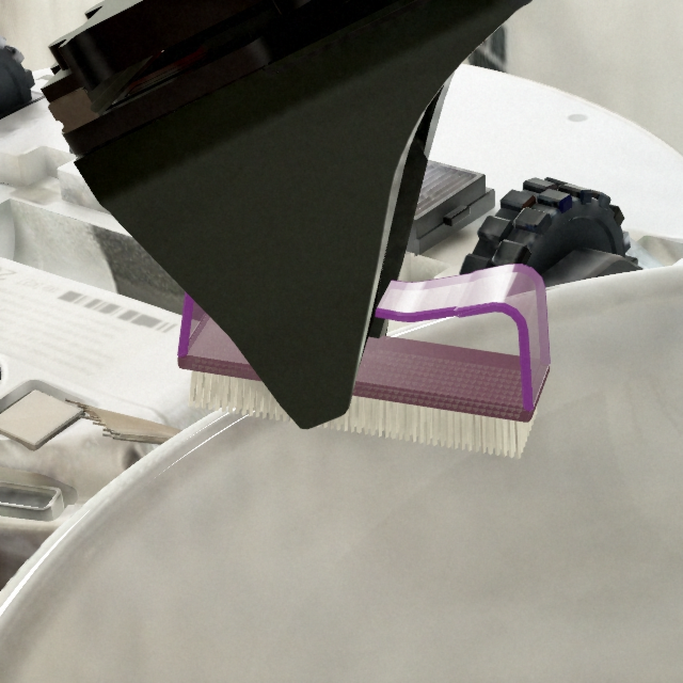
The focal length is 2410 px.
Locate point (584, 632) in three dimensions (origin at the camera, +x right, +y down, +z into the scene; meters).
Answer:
(0.062, 0.074, 0.611)

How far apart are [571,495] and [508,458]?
2.0 centimetres

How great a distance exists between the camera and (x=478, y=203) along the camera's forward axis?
2.590 ft

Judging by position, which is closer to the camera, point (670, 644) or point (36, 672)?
point (36, 672)

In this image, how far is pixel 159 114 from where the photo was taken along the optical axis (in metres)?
0.471

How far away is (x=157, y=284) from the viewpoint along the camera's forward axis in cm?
81.5

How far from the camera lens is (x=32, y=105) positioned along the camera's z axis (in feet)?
2.914

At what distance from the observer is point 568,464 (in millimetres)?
617

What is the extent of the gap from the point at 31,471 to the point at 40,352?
0.056 meters

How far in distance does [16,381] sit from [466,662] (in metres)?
0.178

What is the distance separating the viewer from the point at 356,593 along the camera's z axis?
58.7 cm

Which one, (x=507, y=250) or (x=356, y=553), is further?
(x=507, y=250)

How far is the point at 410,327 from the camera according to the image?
1.972 ft

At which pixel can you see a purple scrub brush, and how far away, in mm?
(396, 387), 515 mm

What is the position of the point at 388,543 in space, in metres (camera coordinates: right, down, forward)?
(0.012, 0.050, 0.594)

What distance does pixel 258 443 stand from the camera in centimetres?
56.6

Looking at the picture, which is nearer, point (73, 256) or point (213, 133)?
point (213, 133)

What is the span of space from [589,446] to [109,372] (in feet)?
0.523
